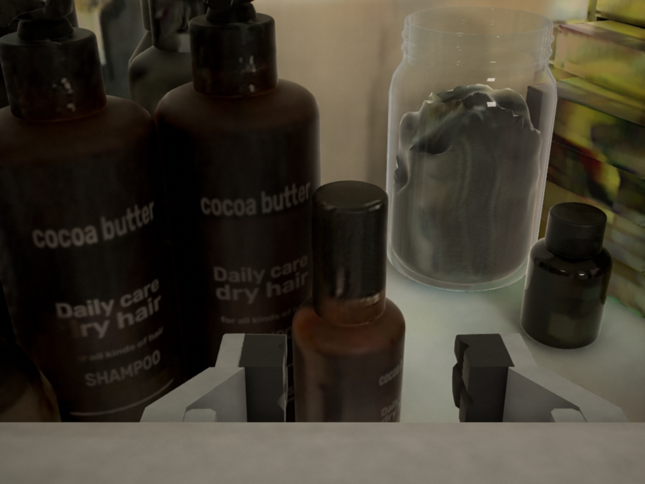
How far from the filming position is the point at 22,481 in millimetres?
109

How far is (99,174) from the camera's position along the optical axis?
0.786 feet

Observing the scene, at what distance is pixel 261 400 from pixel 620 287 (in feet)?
1.20

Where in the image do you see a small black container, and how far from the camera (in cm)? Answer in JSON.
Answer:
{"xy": [565, 289], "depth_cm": 40.6}

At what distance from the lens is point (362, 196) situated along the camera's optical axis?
25.1cm

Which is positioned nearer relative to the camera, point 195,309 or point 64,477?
point 64,477

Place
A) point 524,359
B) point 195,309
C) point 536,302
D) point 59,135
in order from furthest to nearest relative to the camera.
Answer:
point 536,302 → point 195,309 → point 59,135 → point 524,359

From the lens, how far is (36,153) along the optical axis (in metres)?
0.23

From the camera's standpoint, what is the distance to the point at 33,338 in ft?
0.88

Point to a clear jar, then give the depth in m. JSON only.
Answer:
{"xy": [496, 78], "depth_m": 0.416}

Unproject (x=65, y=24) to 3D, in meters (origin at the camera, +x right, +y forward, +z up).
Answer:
(-0.084, 0.241, 0.071)

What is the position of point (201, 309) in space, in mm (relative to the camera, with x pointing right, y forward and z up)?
(-48, 293, -27)

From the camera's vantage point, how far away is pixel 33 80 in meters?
0.23

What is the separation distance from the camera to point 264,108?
0.858ft

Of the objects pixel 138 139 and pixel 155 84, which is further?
pixel 155 84

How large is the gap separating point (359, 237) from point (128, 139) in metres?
0.08

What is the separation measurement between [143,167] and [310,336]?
83mm

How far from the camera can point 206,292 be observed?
0.29 m

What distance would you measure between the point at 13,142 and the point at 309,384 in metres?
0.13
